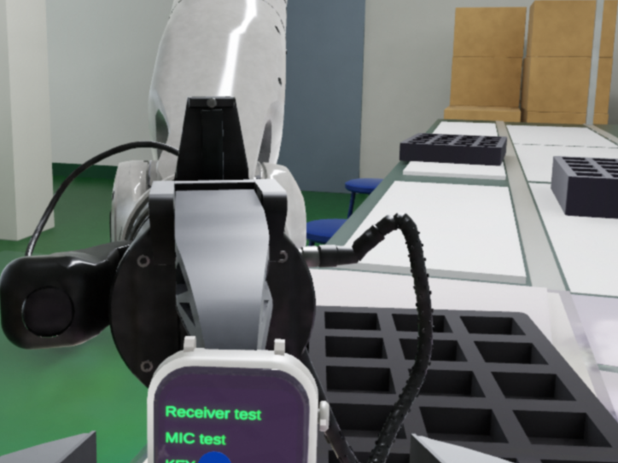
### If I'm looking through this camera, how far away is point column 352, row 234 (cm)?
137.3 cm.

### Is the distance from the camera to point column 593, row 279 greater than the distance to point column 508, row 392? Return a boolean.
True

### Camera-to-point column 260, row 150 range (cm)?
46.1 cm.

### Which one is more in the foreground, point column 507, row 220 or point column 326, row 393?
Point column 326, row 393.

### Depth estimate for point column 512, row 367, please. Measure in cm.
67.4 cm.

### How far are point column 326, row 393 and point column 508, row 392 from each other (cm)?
17.0 cm.

